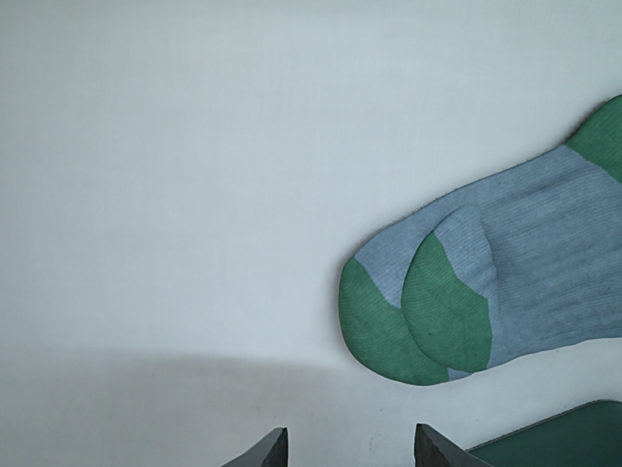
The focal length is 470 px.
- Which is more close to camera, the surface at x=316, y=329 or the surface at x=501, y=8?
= surface at x=501, y=8
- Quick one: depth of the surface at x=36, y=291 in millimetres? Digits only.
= 251
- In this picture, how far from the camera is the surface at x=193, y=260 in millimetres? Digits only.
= 236
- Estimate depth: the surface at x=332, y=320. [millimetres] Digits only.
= 243
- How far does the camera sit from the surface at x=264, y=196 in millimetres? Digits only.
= 220
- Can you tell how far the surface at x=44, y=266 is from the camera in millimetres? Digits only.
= 244
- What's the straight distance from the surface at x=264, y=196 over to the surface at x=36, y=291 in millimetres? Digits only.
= 133
